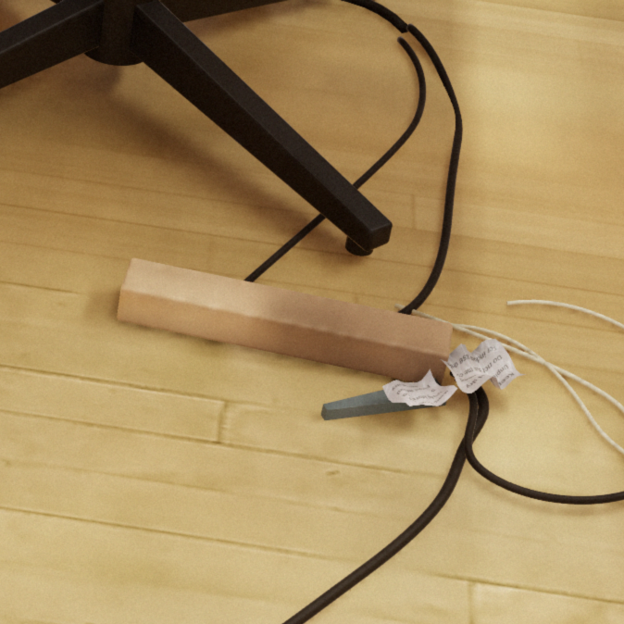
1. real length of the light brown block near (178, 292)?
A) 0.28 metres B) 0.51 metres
A) 0.28 metres
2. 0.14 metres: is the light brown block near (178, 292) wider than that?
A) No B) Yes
A) No
